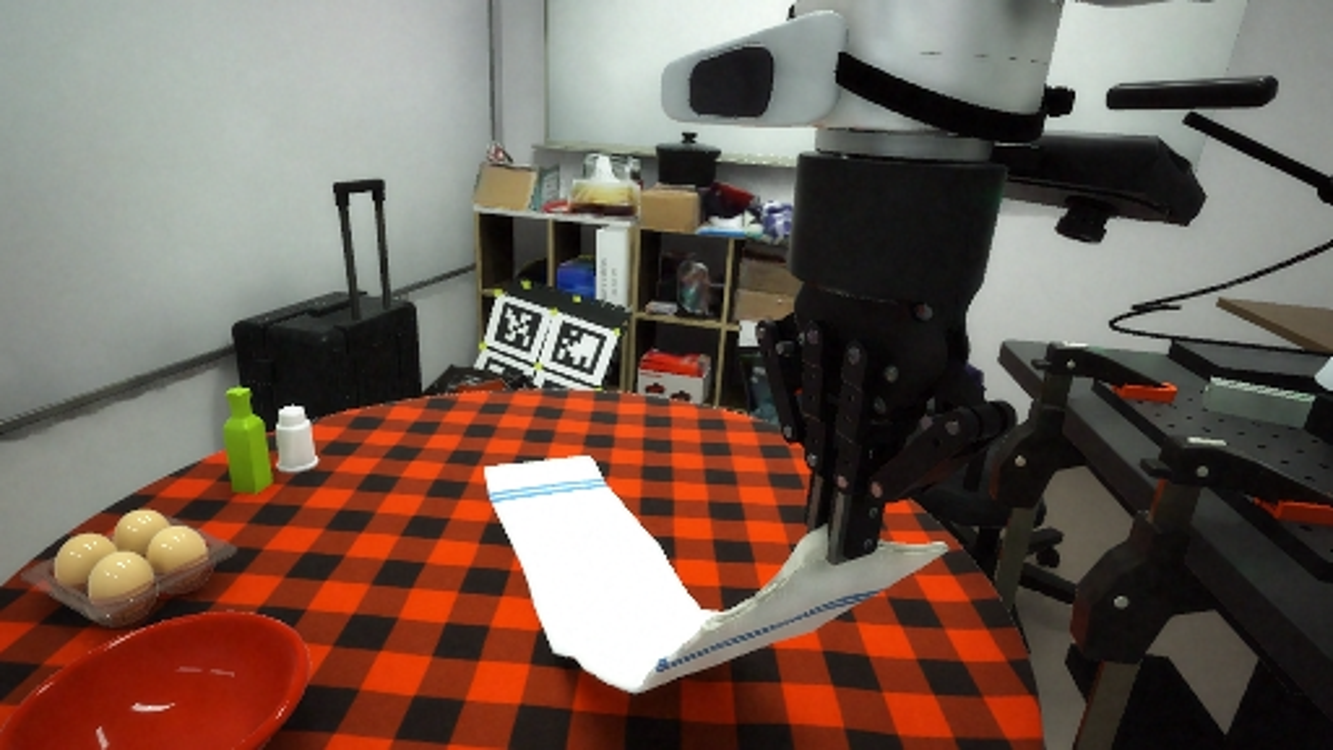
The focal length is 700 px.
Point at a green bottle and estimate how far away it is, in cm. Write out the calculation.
Pixel: (246, 430)
Opposite edges: (238, 388), (253, 494)
Size in pixels = sqrt((253 - 238)^2 + (494 - 388)^2) = 107 px
Real size ≈ 12.1 cm
Depth = focal length * real size / size in pixels = 700 * 12.1 / 107 = 79.2 cm
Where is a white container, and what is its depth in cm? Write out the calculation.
Pixel: (298, 444)
Opposite edges: (296, 406), (296, 471)
Size in pixels = 471 - 406 = 65 px
Real size ≈ 7.8 cm
Depth = focal length * real size / size in pixels = 700 * 7.8 / 65 = 84.0 cm
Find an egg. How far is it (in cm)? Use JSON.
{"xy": [118, 563], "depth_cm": 55.9}
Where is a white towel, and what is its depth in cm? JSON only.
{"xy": [592, 592], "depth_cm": 63.8}
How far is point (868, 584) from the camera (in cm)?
36.8
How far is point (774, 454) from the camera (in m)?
0.95
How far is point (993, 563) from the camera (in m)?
1.81
